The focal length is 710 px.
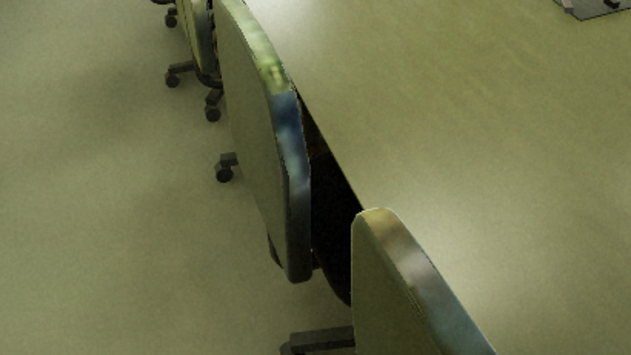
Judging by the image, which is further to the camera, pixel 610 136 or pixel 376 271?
pixel 610 136

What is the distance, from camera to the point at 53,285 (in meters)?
1.884

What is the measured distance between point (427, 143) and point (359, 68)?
0.824 ft

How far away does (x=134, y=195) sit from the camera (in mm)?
2183

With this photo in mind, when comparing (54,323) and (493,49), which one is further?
(54,323)

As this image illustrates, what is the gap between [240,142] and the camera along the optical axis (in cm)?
129.4

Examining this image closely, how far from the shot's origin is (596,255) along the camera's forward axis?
808 mm

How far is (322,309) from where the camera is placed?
175.2 cm

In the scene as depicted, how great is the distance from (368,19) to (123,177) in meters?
1.205

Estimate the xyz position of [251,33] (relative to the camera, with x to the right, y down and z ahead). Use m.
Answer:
(-0.092, -0.207, 1.003)

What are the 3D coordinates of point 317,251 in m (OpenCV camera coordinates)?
(0.002, 0.130, 1.257)

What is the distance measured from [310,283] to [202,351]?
1.078 feet

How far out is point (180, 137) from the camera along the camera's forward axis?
2.437m

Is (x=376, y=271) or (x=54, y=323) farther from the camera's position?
(x=54, y=323)

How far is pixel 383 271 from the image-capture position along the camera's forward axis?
0.610 m

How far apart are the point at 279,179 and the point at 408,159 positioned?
180mm

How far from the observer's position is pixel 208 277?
6.130ft
